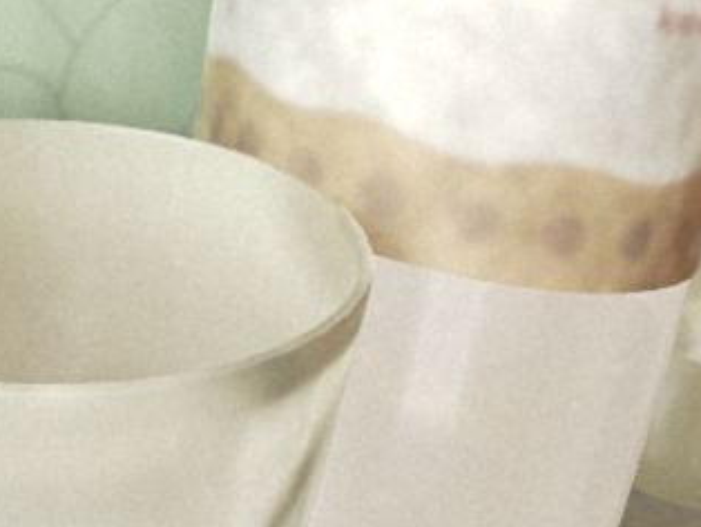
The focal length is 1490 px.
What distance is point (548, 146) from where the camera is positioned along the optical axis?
193mm

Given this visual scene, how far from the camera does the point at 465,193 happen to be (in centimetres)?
19.5

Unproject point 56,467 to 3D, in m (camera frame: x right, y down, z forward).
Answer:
(-0.029, 0.021, 0.148)

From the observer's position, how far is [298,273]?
20.2 cm

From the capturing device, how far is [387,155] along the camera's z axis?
0.641ft

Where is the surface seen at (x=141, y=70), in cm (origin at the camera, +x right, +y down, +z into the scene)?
(-3.4, -3.1, 24.2)

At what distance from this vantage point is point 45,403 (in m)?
0.144

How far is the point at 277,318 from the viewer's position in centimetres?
20.6

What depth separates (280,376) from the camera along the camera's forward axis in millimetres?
157

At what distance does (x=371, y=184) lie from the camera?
197 millimetres

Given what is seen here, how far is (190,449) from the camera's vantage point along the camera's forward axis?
0.153 meters

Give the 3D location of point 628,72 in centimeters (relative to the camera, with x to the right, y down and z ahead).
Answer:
(3.5, -2.4, 19.2)
